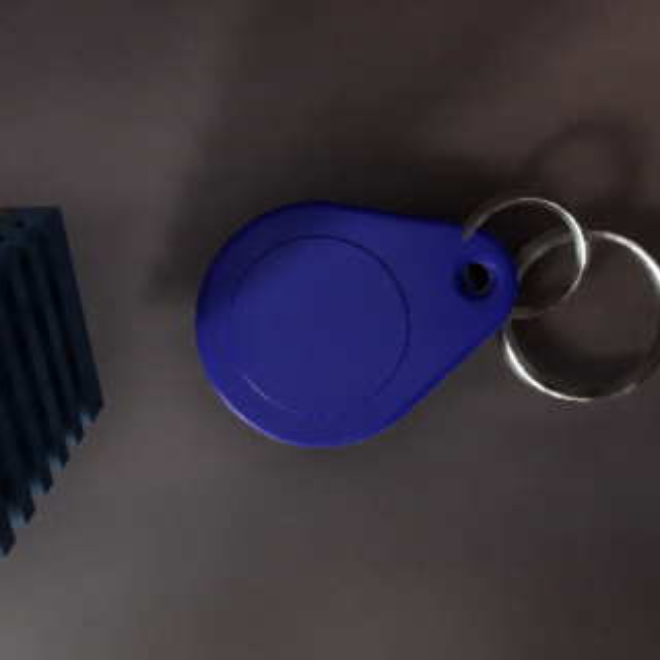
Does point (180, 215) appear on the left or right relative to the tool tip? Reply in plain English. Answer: It's left for point (180, 215).
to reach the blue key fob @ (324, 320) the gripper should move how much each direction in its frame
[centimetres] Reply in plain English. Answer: Move the gripper 0.9 centimetres left, 0.4 centimetres down and 0.6 centimetres forward.
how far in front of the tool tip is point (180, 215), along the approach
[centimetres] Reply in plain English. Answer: Still 1.6 centimetres.
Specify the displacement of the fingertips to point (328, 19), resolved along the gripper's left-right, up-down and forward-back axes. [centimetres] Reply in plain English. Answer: Estimate: 0.9 centimetres left, 2.8 centimetres up and 2.5 centimetres forward.
